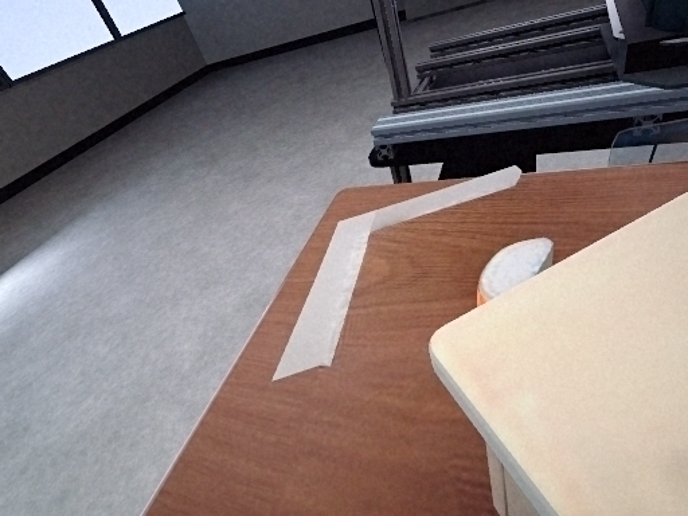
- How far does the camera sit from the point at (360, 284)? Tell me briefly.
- I'd estimate 26.8 centimetres.
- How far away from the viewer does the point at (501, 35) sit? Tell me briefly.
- About 60.9 centimetres from the camera.
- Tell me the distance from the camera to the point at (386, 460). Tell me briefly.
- Its depth is about 17.5 centimetres.
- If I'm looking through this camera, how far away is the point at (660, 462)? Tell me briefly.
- Looks like 6.2 centimetres.
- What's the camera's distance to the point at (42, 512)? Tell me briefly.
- Depth: 97.4 centimetres.
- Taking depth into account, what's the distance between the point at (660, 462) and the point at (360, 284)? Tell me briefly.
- The distance is about 21.0 centimetres.
